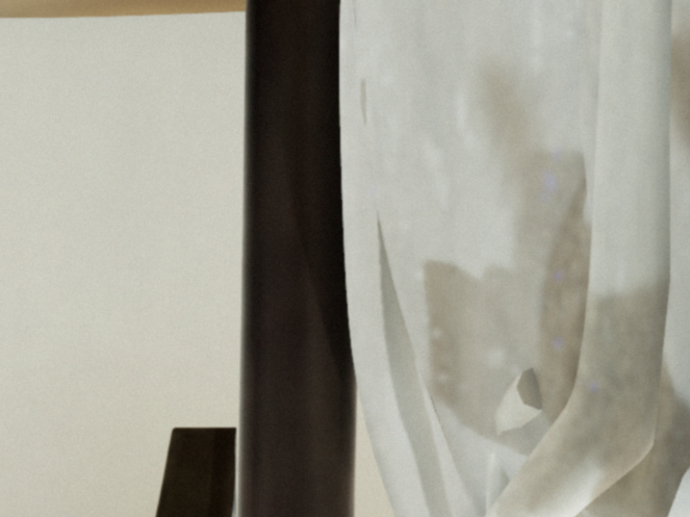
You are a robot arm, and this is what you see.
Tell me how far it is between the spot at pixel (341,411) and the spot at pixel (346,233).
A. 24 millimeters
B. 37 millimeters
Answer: B.
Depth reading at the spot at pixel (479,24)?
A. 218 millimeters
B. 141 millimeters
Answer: B.
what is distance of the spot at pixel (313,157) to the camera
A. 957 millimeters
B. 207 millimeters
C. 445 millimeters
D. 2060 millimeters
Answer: B.
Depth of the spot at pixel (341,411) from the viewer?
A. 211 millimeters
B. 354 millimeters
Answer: A.
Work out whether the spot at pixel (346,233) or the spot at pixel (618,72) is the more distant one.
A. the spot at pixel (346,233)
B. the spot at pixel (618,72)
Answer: A.
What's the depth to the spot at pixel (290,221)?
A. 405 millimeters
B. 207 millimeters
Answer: B.
